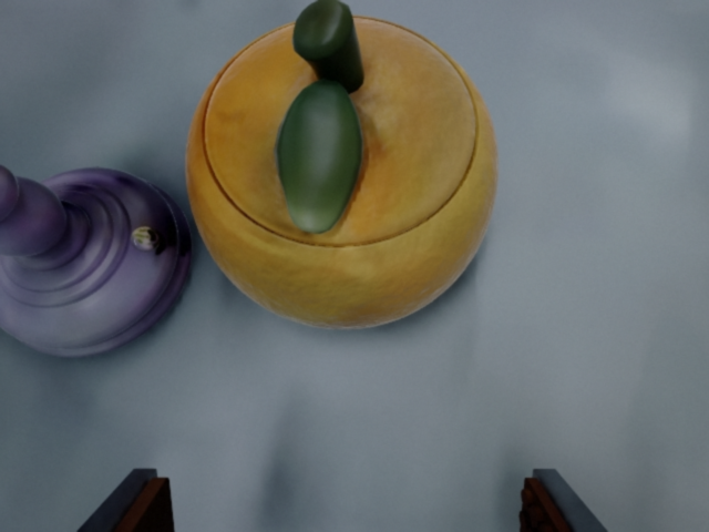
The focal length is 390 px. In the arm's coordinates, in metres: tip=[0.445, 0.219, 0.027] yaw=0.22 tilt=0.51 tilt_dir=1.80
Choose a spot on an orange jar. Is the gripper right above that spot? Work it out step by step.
Orange jar: pixel (410, 280)
Going straight down, the gripper lands at: (349, 454)
Offset right in the image ≈ 0.017 m
Offset up in the image ≈ 0.047 m
Image right, in the arm's axes = (cos(yaw), sin(yaw)) = (cos(0.22), sin(0.22)) = (0.976, 0.218)
Image up, in the arm's axes = (-sin(yaw), cos(yaw)) = (-0.218, 0.976)
Move = offset right * image right + offset up * image up = 0.017 * (0.976, 0.218) + 0.047 * (-0.218, 0.976) = (0.006, 0.050) m
Target = tip + move = (0.445, 0.219) + (0.006, 0.050) = (0.451, 0.269) m
Distance to move = sqrt(0.006^2 + 0.050^2) = 0.050 m
Lined up (within 0.02 m)? 0.050 >= 0.02, so no
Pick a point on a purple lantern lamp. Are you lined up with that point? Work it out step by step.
Purple lantern lamp: pixel (124, 263)
Going straight down, the gripper lands at: (349, 454)
Offset right in the image ≈ -0.078 m
Offset up in the image ≈ 0.063 m
Image right, in the arm's axes = (cos(yaw), sin(yaw)) = (cos(0.22), sin(0.22)) = (0.976, 0.218)
Image up, in the arm's axes = (-sin(yaw), cos(yaw)) = (-0.218, 0.976)
Move = offset right * image right + offset up * image up = -0.078 * (0.976, 0.218) + 0.063 * (-0.218, 0.976) = (-0.090, 0.044) m
Target = tip + move = (0.445, 0.219) + (-0.090, 0.044) = (0.355, 0.263) m
Distance to move = sqrt((-0.090)^2 + 0.044^2) = 0.100 m
Lined up (within 0.02 m)? 0.100 >= 0.02, so no
